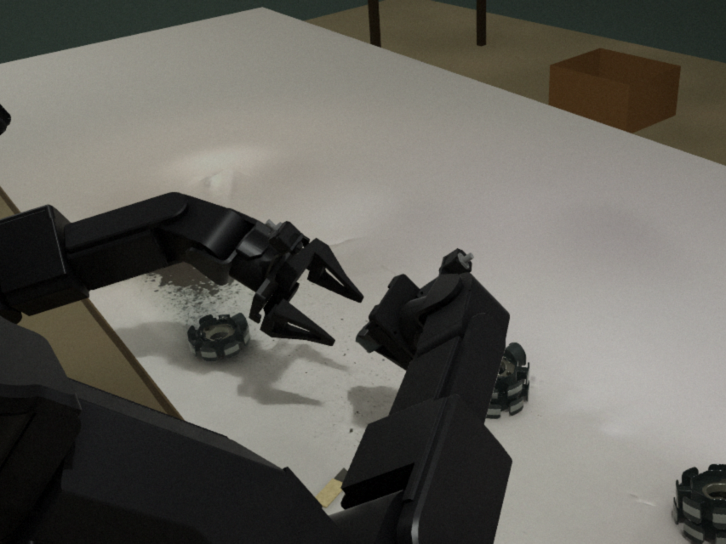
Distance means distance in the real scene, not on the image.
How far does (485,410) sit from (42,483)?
0.419 m

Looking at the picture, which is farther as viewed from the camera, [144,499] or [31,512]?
[144,499]

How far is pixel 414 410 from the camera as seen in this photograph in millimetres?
716

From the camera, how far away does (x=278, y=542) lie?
0.526 m

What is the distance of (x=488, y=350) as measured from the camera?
2.660 ft

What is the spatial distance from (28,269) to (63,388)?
64.4 centimetres

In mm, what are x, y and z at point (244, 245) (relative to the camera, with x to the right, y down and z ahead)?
(-134, -30, 1019)

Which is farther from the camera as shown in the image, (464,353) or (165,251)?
(165,251)

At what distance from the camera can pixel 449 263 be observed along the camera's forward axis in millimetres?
993

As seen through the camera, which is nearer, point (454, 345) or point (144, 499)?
point (144, 499)

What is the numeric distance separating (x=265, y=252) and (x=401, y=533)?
490mm

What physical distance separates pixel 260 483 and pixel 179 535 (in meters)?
0.068

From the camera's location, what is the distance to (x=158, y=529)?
472 mm

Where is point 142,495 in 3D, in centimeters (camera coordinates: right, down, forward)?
(-11.5, 11.7, 46.8)

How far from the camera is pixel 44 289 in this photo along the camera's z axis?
1030 mm

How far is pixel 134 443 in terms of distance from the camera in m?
0.478

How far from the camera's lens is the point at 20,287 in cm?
102.1
